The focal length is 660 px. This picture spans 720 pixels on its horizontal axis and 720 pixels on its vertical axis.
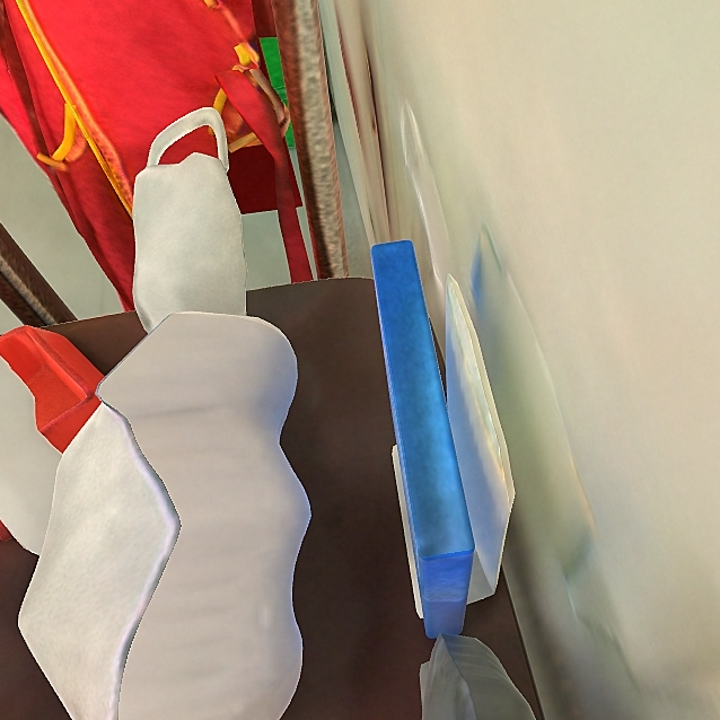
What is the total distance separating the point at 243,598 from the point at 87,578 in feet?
0.192

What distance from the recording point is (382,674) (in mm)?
357

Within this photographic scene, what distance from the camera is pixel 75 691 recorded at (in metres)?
0.238

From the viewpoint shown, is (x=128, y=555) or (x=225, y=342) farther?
(x=225, y=342)

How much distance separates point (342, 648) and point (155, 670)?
6.19 inches

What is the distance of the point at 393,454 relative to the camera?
422 mm

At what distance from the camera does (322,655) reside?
0.366 m

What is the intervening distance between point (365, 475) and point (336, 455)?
0.024 meters

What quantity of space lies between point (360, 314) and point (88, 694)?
1.019 feet

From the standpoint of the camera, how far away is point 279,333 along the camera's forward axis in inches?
13.51

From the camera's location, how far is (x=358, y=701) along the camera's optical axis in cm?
35.1

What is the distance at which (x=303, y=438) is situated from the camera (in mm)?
438

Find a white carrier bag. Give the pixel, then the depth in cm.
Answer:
(180, 251), 37.4 cm

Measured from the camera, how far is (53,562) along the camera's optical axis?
0.261 metres

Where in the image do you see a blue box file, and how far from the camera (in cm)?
[446, 568], 24.1 cm

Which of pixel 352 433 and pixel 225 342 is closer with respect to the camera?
pixel 225 342

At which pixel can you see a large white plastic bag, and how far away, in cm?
[213,669], 24.3 cm

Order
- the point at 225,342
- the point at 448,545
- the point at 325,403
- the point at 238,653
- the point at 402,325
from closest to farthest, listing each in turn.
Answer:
the point at 448,545 → the point at 238,653 → the point at 402,325 → the point at 225,342 → the point at 325,403

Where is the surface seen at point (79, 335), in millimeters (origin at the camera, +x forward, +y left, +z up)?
(507, 212, 18)

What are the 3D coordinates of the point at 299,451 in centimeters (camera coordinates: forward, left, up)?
(43.3, 3.9, -6.0)
